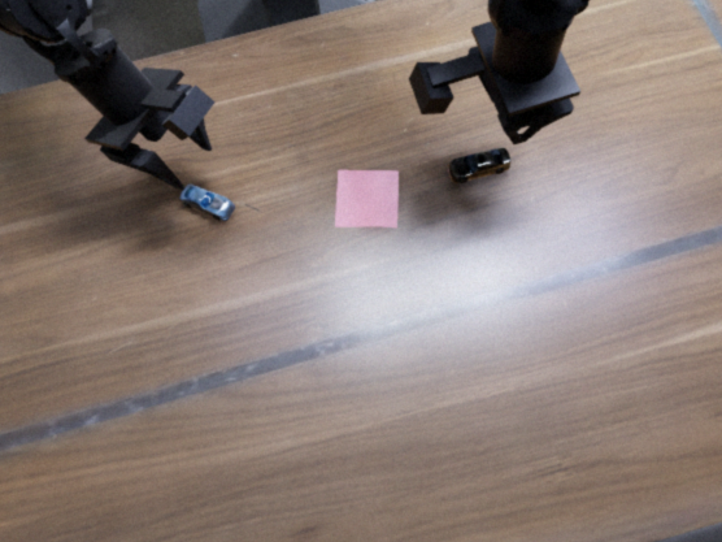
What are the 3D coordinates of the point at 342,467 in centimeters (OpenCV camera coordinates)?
(-2.0, 20.3, 53.1)

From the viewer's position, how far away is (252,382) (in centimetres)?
56.4

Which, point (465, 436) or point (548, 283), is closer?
point (465, 436)

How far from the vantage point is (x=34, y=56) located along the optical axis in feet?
4.628

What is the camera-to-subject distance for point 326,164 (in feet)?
2.129

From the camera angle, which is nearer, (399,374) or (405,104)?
(399,374)

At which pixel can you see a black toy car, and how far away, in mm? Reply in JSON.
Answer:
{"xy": [490, 164], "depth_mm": 613}

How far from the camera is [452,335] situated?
569 mm

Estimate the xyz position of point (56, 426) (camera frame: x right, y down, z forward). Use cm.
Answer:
(-33.5, 17.1, 56.0)

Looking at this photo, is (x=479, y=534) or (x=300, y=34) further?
(x=300, y=34)

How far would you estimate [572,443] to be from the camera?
1.730 ft

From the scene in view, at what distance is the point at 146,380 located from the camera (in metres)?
0.571

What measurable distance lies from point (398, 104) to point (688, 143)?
1.192ft

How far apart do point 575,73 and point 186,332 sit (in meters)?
0.594

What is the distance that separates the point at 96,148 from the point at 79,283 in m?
0.190

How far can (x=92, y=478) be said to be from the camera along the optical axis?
21.28 inches

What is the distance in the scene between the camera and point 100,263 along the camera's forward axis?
62.1 centimetres

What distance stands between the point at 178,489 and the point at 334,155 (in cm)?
42.4

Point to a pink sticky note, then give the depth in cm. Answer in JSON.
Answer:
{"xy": [381, 194], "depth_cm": 62.9}
